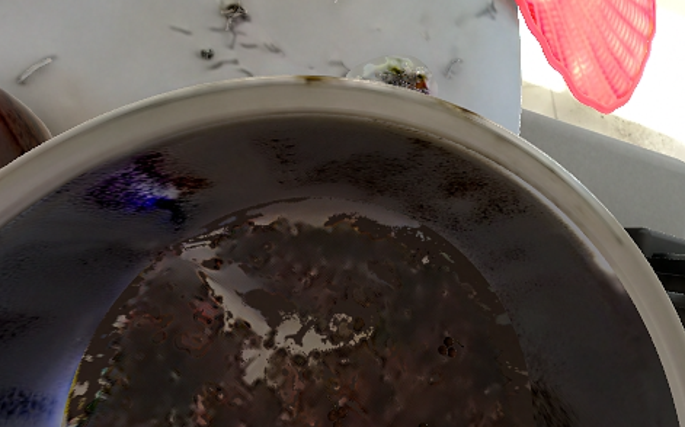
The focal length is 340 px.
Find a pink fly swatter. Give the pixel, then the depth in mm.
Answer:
(610, 12), 225 mm

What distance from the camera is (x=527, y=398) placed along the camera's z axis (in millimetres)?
165

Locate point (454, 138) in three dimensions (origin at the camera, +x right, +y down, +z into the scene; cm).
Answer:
(3.8, -2.6, 11.2)

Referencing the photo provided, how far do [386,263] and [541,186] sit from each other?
8.2 cm

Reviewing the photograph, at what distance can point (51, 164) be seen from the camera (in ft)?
0.321

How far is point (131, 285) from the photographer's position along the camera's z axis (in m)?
0.150

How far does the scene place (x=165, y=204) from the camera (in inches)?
5.25

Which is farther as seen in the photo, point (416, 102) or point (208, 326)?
point (208, 326)

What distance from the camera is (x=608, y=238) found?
11.5 centimetres

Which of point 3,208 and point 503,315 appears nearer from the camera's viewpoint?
point 3,208

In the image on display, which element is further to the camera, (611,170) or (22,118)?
(611,170)

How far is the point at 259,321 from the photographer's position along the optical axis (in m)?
0.162

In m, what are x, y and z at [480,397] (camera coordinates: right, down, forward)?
(0.069, 0.091, 0.170)

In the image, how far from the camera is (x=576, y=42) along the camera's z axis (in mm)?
211

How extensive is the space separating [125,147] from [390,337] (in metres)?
0.132

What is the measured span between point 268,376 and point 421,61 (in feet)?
0.592

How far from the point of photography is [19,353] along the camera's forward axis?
0.415 ft

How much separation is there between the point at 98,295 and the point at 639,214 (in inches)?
25.08
